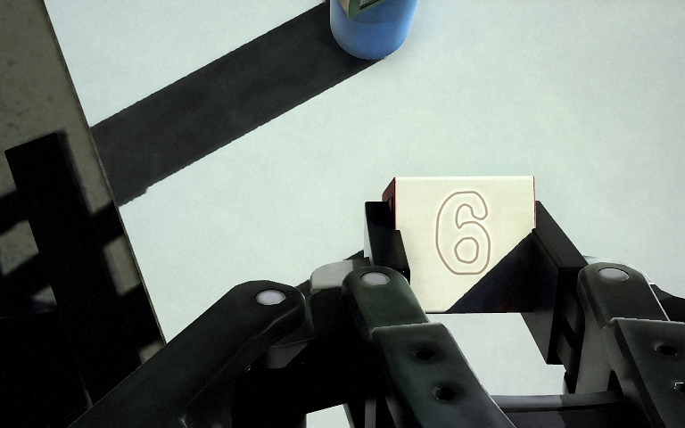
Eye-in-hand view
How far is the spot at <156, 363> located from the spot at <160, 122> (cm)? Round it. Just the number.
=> 17
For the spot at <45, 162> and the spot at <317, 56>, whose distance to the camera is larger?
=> spot at <45, 162>
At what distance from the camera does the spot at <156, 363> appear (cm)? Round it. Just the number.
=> 10
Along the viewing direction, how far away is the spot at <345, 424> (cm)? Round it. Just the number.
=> 25
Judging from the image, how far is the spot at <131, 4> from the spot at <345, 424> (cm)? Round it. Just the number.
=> 17
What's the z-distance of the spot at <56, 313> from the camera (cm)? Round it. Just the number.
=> 96
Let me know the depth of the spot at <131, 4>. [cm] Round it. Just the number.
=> 26
